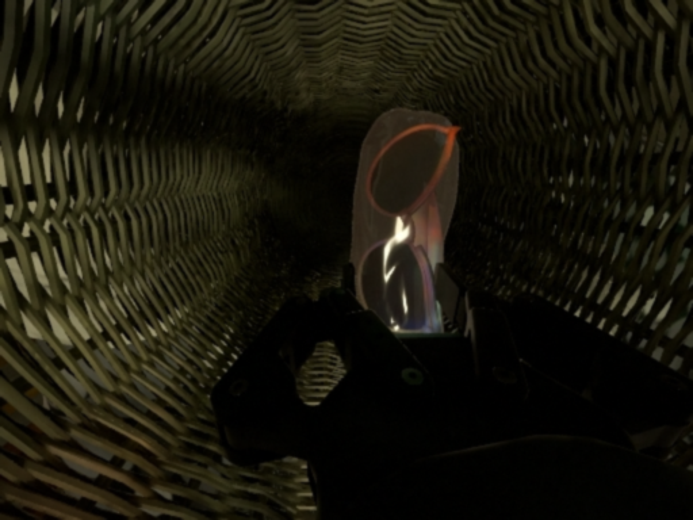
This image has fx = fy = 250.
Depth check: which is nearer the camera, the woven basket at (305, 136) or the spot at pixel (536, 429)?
spot at pixel (536, 429)

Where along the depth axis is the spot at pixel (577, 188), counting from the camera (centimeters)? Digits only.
13.9

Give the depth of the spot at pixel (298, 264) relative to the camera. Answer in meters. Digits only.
0.296

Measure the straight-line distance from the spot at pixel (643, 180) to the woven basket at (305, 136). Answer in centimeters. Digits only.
23.5

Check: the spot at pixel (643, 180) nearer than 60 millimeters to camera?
No.

